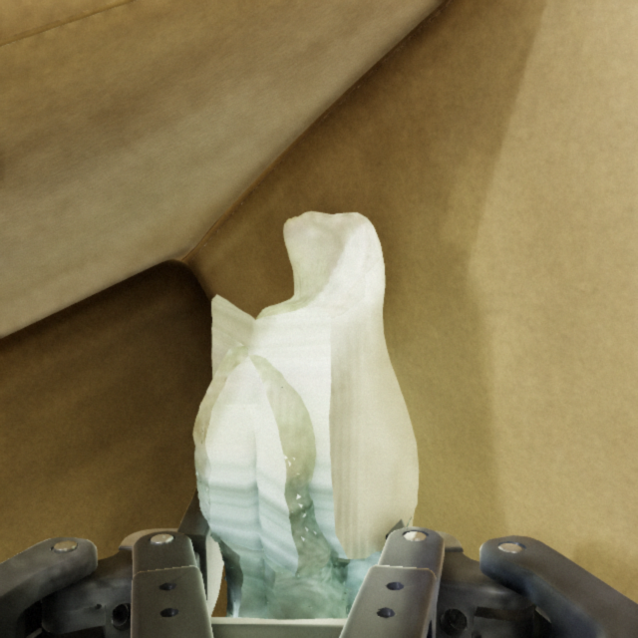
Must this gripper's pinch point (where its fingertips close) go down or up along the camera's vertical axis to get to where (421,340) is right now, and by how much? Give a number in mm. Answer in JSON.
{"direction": "up", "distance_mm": 48}

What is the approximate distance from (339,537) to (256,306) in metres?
0.161

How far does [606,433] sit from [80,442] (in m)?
0.231

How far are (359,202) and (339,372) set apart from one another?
0.075 metres

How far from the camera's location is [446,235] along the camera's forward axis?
18.6 cm

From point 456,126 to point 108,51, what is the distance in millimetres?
90

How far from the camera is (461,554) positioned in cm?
15.8

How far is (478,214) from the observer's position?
0.577 feet

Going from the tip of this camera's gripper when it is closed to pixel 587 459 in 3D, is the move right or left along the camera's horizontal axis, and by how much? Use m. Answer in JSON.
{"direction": "right", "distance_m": 0.070}

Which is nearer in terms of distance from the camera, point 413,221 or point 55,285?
point 413,221

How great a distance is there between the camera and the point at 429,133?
0.590 ft

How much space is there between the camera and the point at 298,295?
17.1cm

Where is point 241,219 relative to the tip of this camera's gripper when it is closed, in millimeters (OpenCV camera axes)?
(-23, -91, 81)

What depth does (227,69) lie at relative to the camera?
0.138m

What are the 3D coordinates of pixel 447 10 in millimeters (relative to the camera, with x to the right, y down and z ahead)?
(29, -70, 168)

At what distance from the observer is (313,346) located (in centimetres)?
15.0

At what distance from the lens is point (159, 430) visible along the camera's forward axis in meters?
0.336

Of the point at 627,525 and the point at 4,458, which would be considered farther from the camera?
the point at 4,458

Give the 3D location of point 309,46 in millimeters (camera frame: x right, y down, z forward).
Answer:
(-2, -55, 150)

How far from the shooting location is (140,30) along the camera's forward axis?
0.107 metres

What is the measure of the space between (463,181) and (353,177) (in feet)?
0.135

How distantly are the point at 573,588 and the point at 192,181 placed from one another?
14.6 cm

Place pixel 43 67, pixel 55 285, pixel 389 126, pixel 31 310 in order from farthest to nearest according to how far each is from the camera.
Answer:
1. pixel 31 310
2. pixel 55 285
3. pixel 389 126
4. pixel 43 67

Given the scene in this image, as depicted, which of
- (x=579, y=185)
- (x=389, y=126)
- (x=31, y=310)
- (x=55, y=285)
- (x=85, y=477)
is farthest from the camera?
(x=85, y=477)

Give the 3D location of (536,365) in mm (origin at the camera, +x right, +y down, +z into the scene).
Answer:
(52, 11, 177)

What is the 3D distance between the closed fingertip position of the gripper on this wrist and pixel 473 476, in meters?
0.052

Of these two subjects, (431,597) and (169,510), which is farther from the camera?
(169,510)
